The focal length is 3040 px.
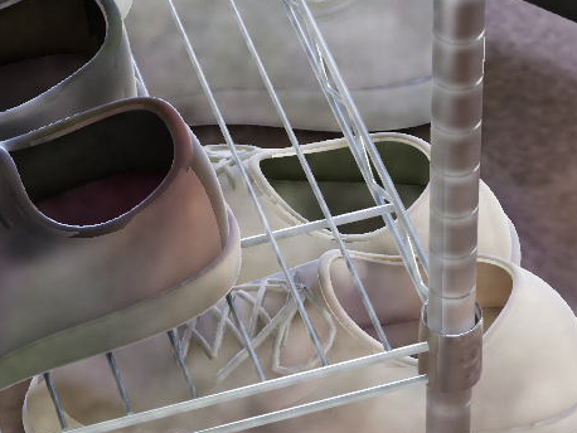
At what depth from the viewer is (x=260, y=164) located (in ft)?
5.329

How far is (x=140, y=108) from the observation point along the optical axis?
136.6cm

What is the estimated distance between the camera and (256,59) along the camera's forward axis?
1.510m

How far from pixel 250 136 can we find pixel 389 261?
18.7 cm

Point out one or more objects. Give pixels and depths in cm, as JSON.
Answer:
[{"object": "shoe rack", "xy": [449, 416], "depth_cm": 141.0}, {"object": "dark shoe", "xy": [142, 232], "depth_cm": 133.7}]

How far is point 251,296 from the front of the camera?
4.938ft

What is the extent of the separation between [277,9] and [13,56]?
23.3 cm

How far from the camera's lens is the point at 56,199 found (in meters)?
1.396

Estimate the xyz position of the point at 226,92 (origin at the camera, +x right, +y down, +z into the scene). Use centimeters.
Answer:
(-3.5, -6.9, 168.2)

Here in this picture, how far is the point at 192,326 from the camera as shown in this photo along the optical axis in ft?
4.919

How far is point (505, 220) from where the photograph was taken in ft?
5.219

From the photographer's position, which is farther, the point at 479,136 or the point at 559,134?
the point at 559,134

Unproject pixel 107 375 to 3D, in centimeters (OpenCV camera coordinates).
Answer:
(-8.9, 7.9, 149.5)

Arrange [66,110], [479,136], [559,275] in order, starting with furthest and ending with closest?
1. [559,275]
2. [66,110]
3. [479,136]

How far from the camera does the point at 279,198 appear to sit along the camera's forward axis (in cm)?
154.2

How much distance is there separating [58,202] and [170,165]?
54 mm

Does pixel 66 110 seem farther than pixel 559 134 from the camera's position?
No

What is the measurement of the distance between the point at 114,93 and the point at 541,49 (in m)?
0.403
